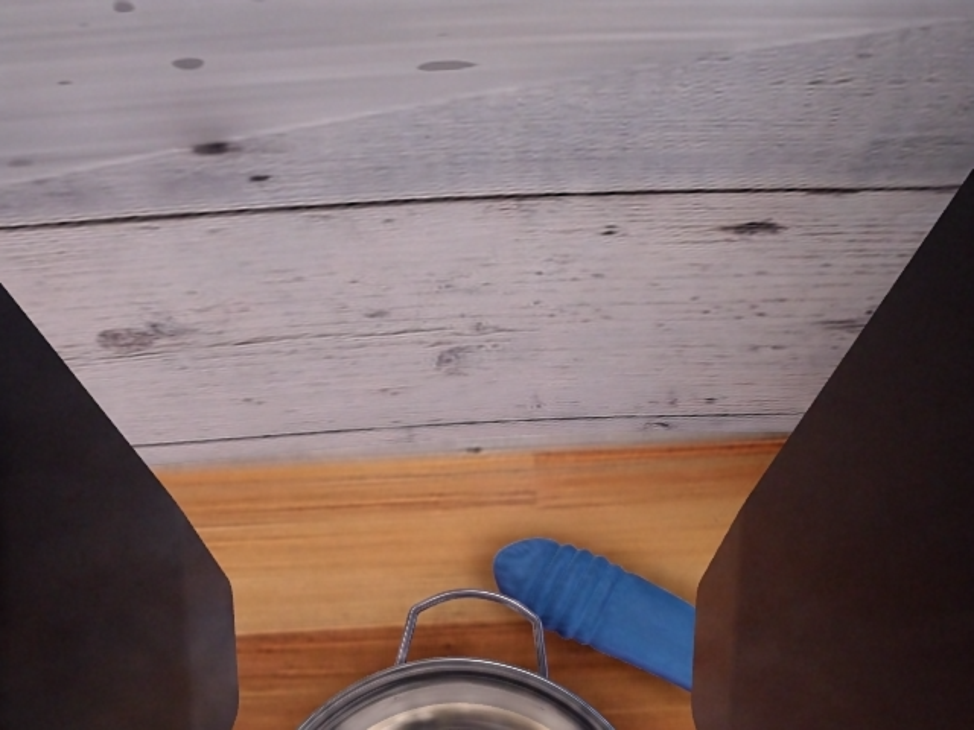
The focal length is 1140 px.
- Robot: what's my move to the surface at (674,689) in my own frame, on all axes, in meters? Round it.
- 0.05 m right, 0.11 m down, 0.18 m forward
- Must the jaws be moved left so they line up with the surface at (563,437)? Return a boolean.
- false
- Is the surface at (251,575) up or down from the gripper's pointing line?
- down
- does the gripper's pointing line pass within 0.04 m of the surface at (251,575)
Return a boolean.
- false
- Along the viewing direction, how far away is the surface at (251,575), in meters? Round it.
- 0.31 m
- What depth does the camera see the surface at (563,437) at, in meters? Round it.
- 0.33 m
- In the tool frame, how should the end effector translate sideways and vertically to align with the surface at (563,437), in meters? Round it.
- 0.02 m right, 0.06 m down
